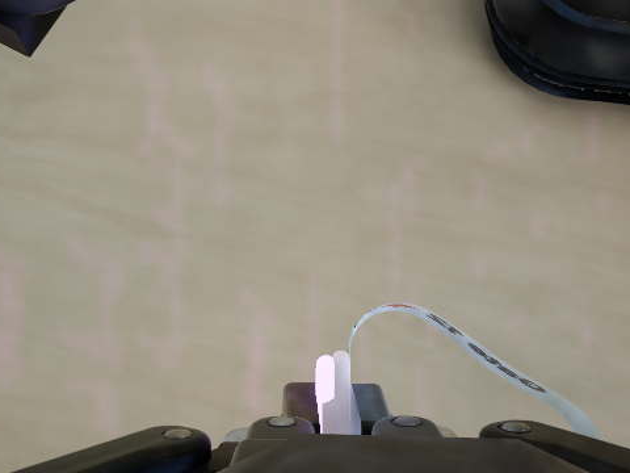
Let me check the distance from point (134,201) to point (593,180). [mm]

Approximately 172 mm

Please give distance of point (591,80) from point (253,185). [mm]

Approximately 126 mm

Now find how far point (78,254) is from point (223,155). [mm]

Approximately 66 mm

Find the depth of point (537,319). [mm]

Approximately 300 mm

